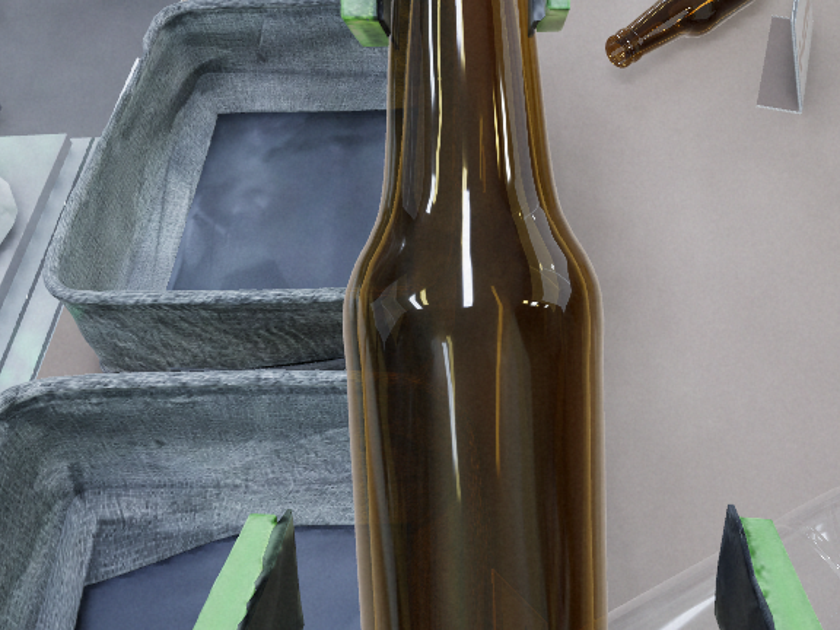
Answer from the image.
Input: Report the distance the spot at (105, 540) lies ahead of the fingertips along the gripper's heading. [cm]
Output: 22.8 cm
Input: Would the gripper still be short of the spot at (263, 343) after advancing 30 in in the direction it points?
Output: nope
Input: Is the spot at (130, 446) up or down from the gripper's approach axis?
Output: down
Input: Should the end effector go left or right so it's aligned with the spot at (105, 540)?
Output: left
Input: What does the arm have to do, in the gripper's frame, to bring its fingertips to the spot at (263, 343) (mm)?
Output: 139 mm to the left, 97 mm down, 307 mm forward
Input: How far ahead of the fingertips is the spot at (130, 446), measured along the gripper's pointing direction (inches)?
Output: 9.3 in
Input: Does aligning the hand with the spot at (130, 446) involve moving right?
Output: nope
